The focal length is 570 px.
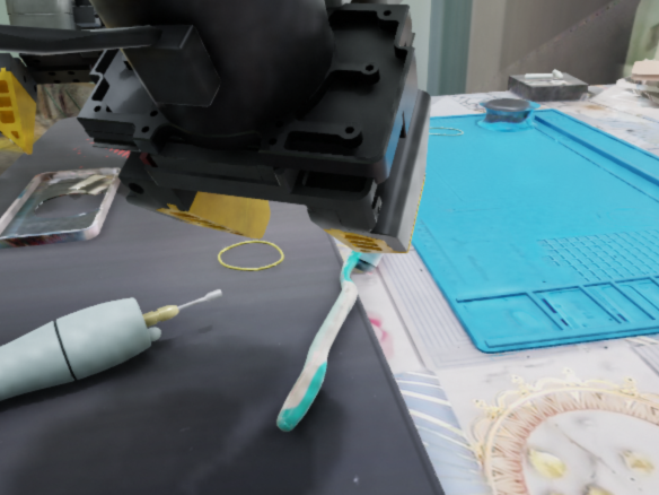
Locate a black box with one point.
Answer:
(561, 92)

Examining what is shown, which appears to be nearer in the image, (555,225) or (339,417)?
(339,417)

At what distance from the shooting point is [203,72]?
0.425ft

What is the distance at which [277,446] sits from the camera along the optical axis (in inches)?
9.76

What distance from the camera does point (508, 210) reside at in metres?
0.466

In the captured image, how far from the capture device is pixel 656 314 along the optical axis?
1.082 ft

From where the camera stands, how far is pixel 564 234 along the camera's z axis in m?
0.425

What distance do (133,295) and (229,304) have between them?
0.212 feet

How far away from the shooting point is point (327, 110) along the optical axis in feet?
0.523

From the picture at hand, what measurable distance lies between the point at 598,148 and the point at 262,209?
1.512 feet

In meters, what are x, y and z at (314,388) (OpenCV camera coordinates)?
(-0.007, 0.065, 0.263)

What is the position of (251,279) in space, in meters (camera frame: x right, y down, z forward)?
(-0.052, 0.021, 0.376)

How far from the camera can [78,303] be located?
0.356m

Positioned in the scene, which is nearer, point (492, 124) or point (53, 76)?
point (53, 76)

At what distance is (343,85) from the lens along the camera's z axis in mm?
163

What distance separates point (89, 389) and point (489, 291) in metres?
0.236

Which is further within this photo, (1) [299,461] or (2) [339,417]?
(2) [339,417]

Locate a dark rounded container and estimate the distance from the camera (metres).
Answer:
[507,115], 0.666 metres

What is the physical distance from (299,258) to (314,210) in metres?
0.234
